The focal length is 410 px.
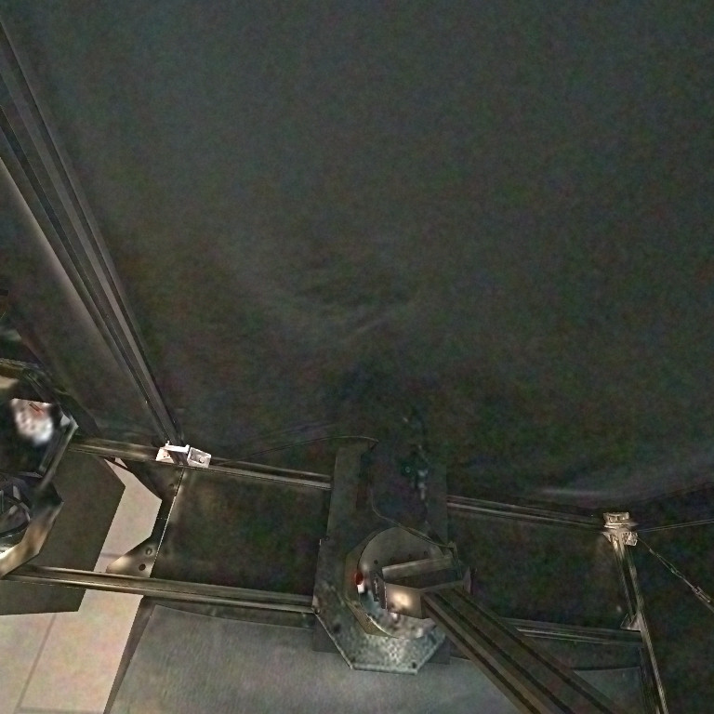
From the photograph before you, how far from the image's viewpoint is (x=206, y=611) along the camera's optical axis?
544mm

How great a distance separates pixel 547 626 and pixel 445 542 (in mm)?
189

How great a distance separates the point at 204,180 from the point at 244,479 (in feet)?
1.607

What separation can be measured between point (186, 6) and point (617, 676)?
2.927ft

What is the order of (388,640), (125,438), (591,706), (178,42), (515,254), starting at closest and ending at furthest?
(178,42), (591,706), (515,254), (388,640), (125,438)

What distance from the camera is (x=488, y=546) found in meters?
0.668

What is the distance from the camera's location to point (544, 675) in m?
0.274

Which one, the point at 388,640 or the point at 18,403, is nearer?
the point at 388,640

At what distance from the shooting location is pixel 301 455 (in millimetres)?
846

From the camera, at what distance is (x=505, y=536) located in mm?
682

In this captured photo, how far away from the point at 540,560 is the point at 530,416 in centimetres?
29.3

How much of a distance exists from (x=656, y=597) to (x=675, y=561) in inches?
2.79

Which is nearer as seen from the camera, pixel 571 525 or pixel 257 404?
pixel 257 404

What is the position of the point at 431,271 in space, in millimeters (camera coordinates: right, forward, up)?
(77, 420, 88)

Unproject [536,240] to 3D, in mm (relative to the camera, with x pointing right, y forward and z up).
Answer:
(163, 371, 106)

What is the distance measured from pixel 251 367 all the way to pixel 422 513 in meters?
0.320

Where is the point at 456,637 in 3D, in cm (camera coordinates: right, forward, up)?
(8.5, 34.9, -23.9)

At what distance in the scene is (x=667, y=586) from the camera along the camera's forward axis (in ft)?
2.065

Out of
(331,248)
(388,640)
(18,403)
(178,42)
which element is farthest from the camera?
(18,403)

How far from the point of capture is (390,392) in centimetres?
63.0

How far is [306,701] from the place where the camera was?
1.702ft

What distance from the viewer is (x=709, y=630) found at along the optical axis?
1.857ft

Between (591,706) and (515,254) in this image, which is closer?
(591,706)
